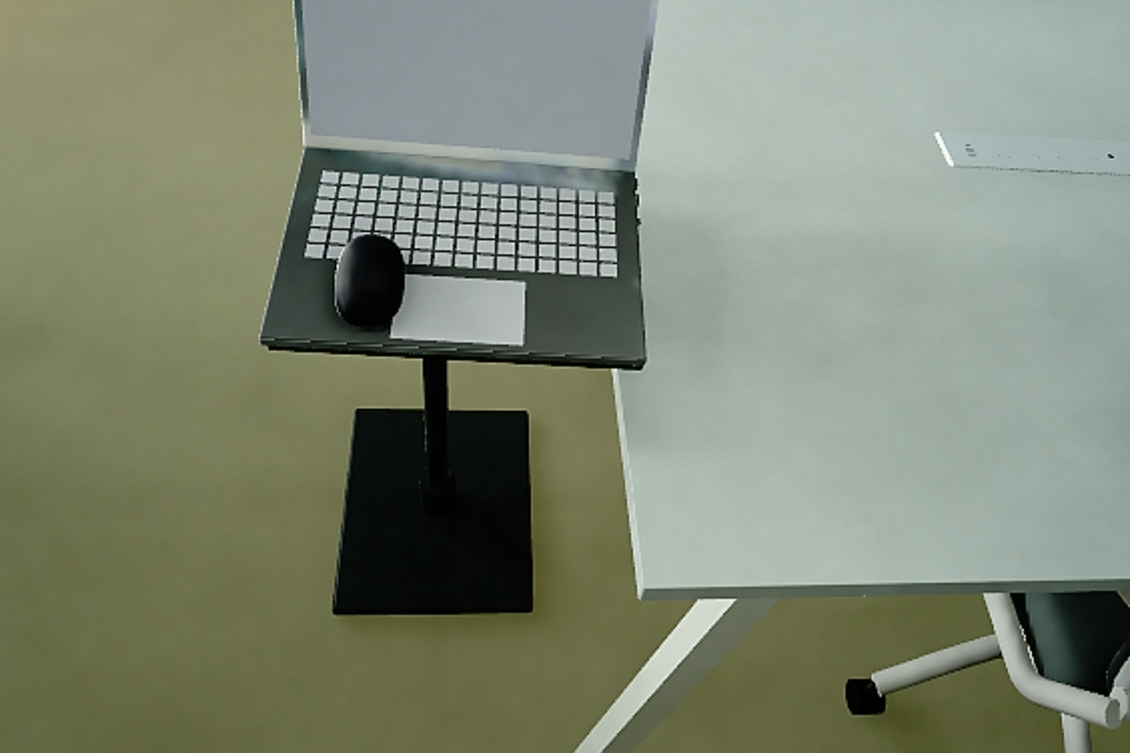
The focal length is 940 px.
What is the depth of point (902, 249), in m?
1.08
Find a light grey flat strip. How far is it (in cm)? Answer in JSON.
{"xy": [996, 159], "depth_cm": 121.0}
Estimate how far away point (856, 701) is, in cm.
146.5
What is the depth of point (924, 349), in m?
0.99
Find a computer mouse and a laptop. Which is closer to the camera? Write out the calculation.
Computer mouse: pixel (373, 281), depth ≈ 77.0 cm
Laptop: pixel (451, 53), depth ≈ 85.0 cm
Depths: 77.0 < 85.0
Answer: computer mouse
